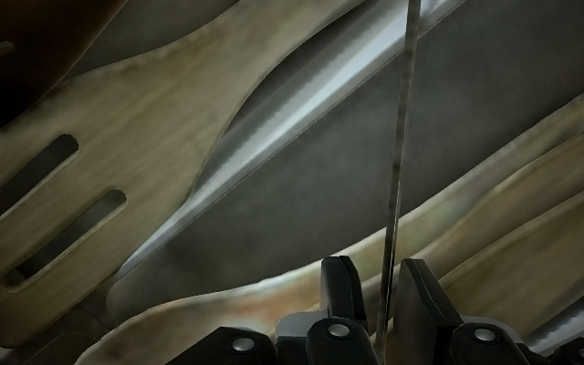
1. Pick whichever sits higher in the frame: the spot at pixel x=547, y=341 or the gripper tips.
the gripper tips
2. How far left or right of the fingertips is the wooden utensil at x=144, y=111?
left 6.2 cm
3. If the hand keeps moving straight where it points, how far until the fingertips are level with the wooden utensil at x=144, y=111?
around 3.4 cm
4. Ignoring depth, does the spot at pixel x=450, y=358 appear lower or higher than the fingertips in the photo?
lower
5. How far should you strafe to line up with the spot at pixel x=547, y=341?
right 5.5 cm
